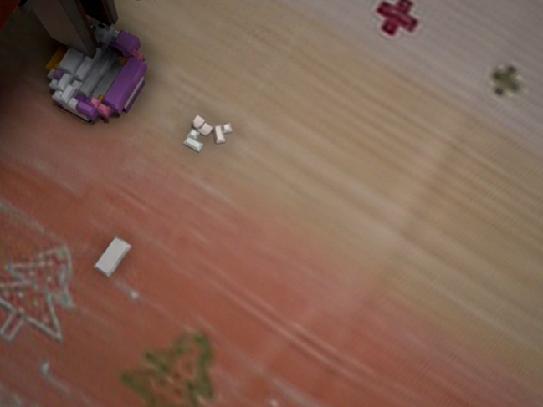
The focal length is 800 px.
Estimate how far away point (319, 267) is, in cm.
35.2
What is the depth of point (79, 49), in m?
0.341
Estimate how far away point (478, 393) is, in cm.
34.7
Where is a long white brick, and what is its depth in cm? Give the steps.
Position in the image: (110, 256)
Edge pixels: (101, 272), (123, 240)
Size in the image = sqrt((123 - 101)^2 + (272 - 240)^2) = 39 px
Actual size: about 1.6 cm
Depth = focal length * actual size / size in the image = 800 * 1.6 / 39 = 32.8 cm
